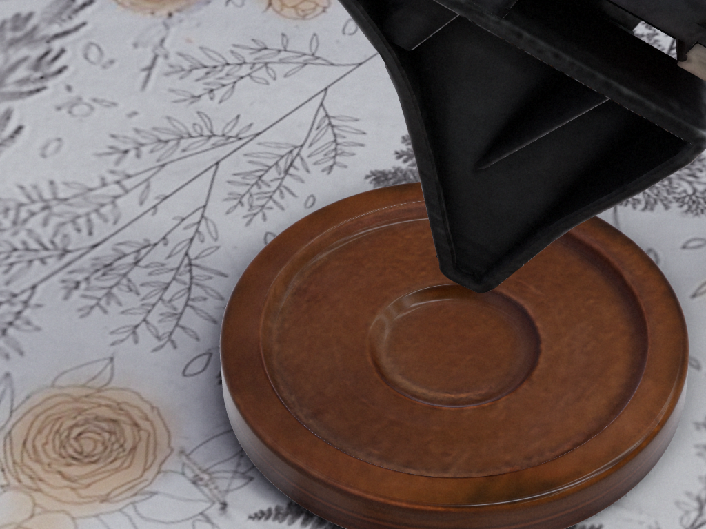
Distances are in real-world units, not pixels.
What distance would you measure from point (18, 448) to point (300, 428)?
0.069 meters

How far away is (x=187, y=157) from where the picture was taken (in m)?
0.677

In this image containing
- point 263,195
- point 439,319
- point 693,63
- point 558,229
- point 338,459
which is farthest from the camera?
point 263,195

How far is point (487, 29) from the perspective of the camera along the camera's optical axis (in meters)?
0.488

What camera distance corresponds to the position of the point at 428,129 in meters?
0.528

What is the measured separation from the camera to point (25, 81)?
701 millimetres

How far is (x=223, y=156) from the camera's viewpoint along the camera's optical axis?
677mm

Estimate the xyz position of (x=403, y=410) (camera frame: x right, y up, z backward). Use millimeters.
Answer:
(12, -34, -597)

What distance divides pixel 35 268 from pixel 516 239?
0.487ft

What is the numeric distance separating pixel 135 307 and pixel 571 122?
0.152 meters

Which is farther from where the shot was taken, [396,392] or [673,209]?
[673,209]

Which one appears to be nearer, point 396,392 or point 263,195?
point 396,392

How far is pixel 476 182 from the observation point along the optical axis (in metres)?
0.542

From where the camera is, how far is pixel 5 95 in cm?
69.7

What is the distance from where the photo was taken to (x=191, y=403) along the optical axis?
61.4 centimetres

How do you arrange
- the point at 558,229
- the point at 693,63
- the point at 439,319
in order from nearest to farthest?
the point at 693,63 < the point at 558,229 < the point at 439,319

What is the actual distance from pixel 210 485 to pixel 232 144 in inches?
4.68

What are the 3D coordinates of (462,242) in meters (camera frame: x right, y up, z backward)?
(0.023, 0.005, -0.556)

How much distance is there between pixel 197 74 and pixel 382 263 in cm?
9.9

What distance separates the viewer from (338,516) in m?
0.582

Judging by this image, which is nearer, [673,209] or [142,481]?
[142,481]

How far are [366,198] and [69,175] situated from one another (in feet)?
0.271

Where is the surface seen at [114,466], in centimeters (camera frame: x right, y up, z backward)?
(-5.5, -4.7, -60.0)
